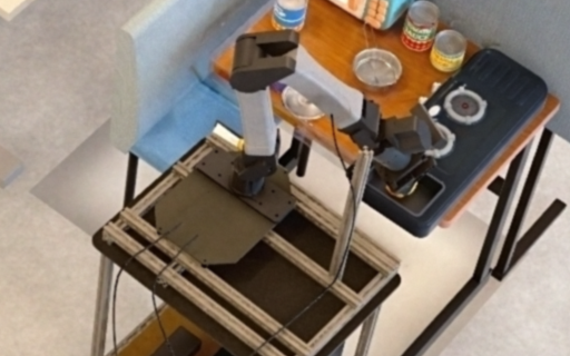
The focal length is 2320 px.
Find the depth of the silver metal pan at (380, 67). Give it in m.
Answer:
4.70
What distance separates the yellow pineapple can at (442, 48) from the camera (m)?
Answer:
4.69
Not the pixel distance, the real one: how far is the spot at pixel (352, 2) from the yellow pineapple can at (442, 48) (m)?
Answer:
0.21
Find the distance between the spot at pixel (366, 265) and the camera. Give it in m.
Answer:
4.47
